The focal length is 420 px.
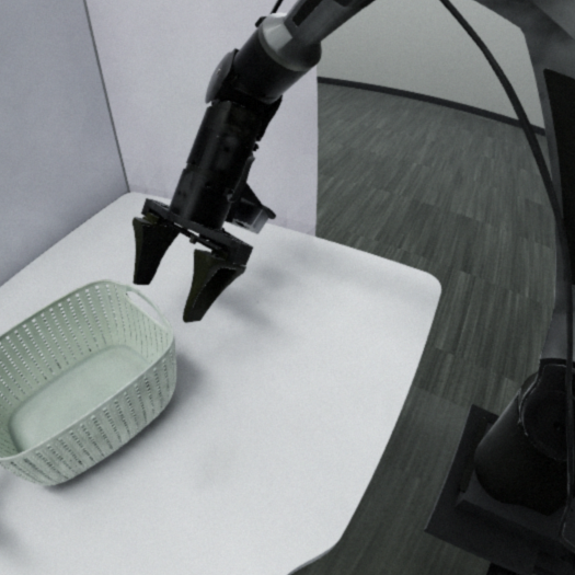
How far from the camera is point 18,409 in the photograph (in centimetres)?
38.6

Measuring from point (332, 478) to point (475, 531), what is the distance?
145 millimetres

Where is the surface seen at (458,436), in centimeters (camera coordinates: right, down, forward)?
(55.7, 44.6, 119.6)

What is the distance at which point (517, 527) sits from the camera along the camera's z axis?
0.281 meters

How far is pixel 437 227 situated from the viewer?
2048 mm

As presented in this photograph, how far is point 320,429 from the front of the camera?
1.322 feet

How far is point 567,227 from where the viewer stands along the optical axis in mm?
199

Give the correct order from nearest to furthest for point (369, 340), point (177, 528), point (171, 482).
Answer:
point (177, 528) → point (171, 482) → point (369, 340)

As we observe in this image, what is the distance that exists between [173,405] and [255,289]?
0.200m

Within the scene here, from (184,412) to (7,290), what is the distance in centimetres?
37.7

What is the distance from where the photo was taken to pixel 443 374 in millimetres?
1376

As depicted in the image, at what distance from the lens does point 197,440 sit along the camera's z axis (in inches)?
15.21

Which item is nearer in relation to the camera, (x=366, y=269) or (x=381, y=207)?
(x=366, y=269)

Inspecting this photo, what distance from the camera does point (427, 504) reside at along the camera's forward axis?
3.390 ft

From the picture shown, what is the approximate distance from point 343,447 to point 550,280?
6.094ft

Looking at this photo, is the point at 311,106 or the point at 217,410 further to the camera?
the point at 311,106

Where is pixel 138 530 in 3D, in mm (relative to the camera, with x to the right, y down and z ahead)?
(-122, 218, 311)
